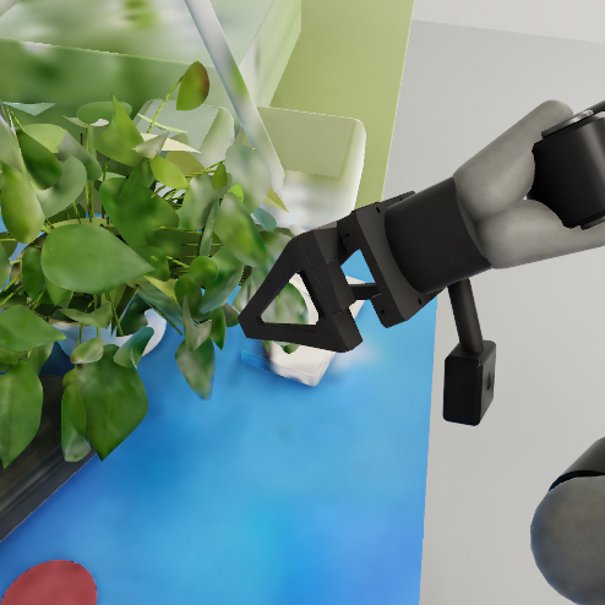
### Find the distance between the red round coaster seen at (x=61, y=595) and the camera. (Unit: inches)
26.0 inches

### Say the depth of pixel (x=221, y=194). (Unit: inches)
27.8 inches

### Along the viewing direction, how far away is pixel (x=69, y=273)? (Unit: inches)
24.7 inches

